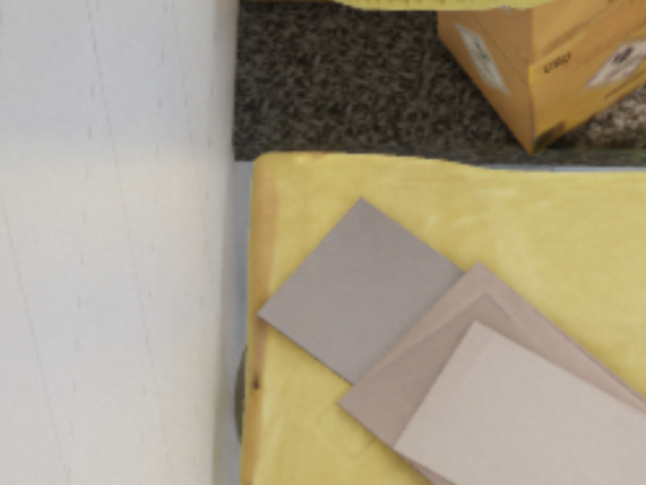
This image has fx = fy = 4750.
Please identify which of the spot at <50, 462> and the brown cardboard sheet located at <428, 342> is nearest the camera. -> spot at <50, 462>
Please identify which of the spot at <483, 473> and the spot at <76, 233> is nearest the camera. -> spot at <76, 233>
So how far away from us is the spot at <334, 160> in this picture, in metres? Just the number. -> 4.5
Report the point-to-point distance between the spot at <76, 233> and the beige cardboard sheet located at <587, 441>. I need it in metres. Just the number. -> 1.3
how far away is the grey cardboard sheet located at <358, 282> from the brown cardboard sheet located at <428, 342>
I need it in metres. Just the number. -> 0.1
